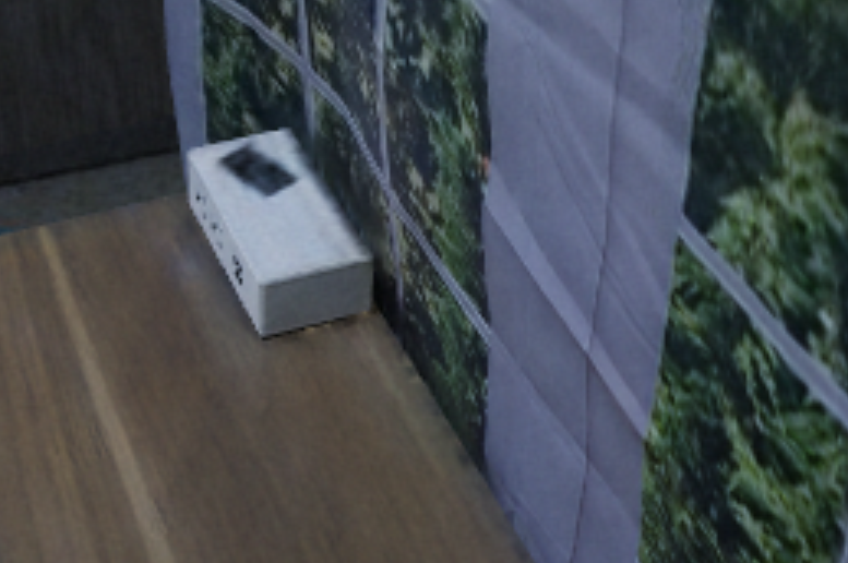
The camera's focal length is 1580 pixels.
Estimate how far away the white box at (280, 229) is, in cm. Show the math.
Actual size ≈ 8.1 cm
Opposite edges: (221, 261), (337, 199)
Size in the image = √((337 − 221)² + (261 − 199)²) = 132 px
Depth = focal length × actual size / size in the image = 1580 × 8.1 / 132 = 97.0 cm
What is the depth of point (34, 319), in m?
0.966
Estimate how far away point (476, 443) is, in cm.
88.0
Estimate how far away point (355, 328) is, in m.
0.945
